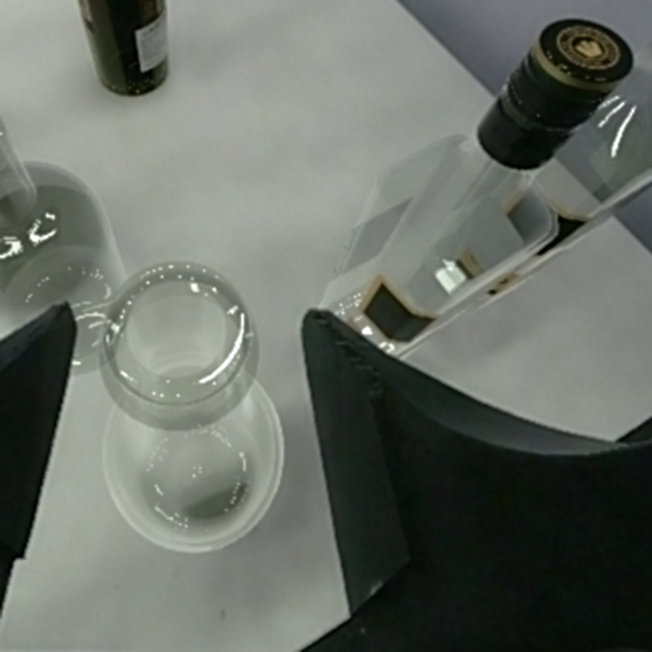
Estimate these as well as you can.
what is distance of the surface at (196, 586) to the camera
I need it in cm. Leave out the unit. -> 35.5
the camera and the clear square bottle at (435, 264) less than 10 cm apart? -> No
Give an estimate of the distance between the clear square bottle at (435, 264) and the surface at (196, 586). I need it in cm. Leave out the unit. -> 25.2
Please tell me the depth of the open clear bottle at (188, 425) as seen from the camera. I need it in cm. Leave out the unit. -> 10.3
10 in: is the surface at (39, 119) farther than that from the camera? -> Yes
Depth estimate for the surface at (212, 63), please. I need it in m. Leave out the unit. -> 0.493
